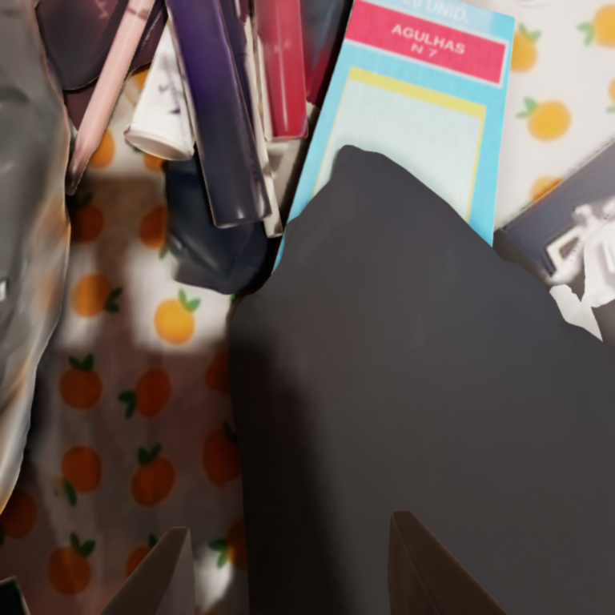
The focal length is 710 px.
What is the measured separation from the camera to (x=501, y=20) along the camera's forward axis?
0.901ft

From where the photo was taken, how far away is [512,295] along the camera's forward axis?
0.836 ft

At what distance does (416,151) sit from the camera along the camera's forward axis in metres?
0.267

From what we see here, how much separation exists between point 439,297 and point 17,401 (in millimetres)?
154

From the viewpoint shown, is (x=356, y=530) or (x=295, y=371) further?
(x=295, y=371)

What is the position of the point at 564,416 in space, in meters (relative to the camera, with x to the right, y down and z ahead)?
(0.086, 0.036, 0.238)

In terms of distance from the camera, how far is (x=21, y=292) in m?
0.237

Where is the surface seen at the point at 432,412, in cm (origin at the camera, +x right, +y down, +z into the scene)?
(4.1, 3.5, 23.5)

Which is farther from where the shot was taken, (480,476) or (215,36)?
(215,36)

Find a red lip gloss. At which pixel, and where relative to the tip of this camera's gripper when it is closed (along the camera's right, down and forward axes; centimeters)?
[273, 50], offset (-1.0, -13.4, 15.5)

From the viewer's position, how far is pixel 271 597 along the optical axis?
0.222 meters

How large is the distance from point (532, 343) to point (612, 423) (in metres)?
0.037

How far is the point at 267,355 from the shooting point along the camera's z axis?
252mm

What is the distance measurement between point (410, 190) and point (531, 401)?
84 mm

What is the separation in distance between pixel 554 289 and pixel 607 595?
0.368 feet

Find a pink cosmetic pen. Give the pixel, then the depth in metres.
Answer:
(102, 98), 0.287 metres

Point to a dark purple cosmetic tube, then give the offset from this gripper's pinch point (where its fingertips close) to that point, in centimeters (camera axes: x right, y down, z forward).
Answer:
[234,178], offset (-2.4, -8.5, 15.1)

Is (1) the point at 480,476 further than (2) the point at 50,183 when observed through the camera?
No

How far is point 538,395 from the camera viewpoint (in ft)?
0.789

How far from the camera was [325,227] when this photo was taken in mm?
253
